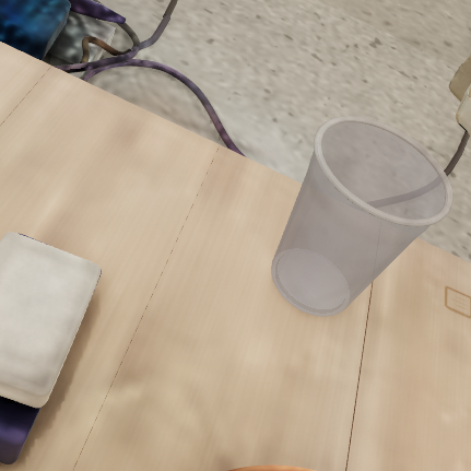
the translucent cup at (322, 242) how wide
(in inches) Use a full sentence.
A grasp on the translucent cup at (322, 242) requires a jaw opening of about 3.4 inches.
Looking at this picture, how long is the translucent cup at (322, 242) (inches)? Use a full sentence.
The estimated length of the translucent cup at (322, 242) is 5.7 inches.
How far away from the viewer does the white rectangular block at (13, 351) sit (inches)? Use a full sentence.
The white rectangular block at (13, 351) appears at a camera distance of 17.1 inches.
